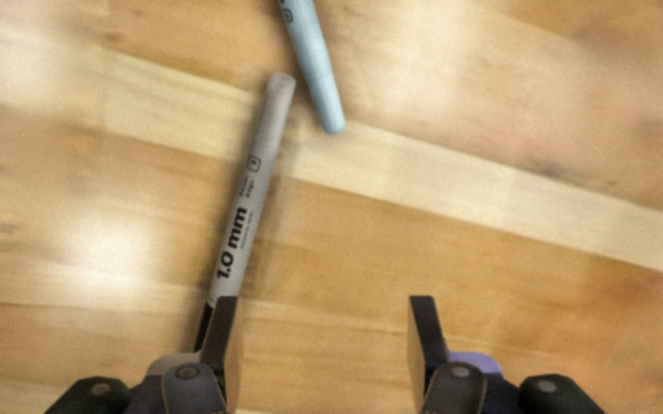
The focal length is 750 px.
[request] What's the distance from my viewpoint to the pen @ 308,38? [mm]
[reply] I'd estimate 239 millimeters.
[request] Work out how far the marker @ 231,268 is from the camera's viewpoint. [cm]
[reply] The marker @ 231,268 sits about 26.8 centimeters away.
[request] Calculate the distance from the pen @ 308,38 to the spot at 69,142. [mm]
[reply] Roughly 85 millimeters in a straight line.
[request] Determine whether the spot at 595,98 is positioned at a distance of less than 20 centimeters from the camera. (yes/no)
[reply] No
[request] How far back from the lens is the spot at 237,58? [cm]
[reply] About 24.7 centimeters from the camera.
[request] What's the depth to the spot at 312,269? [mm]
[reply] Around 291 millimeters.
